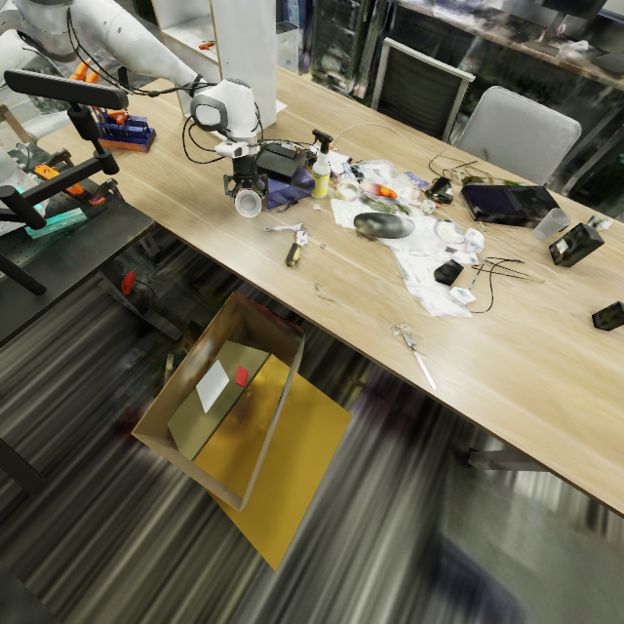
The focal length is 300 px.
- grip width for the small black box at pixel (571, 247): 11.4cm.
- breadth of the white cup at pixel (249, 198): 8.8cm.
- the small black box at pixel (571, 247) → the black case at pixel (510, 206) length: 27.9cm.
